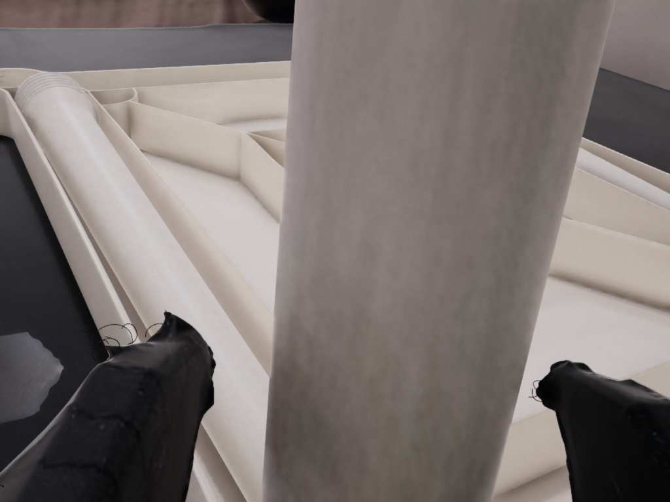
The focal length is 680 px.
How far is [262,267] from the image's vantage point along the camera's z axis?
1.258 feet

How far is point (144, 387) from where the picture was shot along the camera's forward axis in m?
0.081

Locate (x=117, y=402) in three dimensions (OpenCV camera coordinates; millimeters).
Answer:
(-25, 17, 78)

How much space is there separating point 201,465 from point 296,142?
19.9 centimetres

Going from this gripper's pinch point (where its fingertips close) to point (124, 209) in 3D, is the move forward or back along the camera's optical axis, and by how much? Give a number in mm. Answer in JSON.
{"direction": "forward", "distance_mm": 234}

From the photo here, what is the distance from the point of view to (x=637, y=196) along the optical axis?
16.73 inches

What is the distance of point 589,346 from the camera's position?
340 millimetres

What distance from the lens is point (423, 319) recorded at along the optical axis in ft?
0.264

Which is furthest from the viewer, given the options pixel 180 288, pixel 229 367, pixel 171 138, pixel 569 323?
pixel 171 138

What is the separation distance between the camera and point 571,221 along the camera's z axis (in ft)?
1.263

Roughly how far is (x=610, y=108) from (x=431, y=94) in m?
0.769

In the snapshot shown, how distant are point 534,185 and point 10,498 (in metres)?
0.063

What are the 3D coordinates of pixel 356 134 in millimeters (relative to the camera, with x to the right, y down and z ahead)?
(2, -12, 73)

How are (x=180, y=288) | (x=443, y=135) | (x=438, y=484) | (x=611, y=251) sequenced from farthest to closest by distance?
(x=611, y=251)
(x=180, y=288)
(x=438, y=484)
(x=443, y=135)

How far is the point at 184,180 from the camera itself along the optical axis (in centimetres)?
48.1

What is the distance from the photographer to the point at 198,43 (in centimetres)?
88.4

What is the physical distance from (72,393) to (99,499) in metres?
0.242

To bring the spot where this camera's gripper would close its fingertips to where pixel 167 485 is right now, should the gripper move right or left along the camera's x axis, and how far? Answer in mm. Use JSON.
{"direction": "left", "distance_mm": 30}

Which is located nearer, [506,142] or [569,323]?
[506,142]

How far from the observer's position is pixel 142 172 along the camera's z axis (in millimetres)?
426

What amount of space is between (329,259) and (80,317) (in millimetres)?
285

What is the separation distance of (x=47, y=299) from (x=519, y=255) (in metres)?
0.317

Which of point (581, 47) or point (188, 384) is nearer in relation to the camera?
point (581, 47)

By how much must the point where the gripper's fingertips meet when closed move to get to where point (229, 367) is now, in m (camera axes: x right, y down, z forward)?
(-0.047, 0.026, 0.140)

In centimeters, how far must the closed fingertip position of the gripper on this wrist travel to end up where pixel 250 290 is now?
18.7

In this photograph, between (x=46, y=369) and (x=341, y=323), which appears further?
(x=46, y=369)

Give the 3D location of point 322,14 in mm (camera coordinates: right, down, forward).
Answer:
(-1, -25, 72)
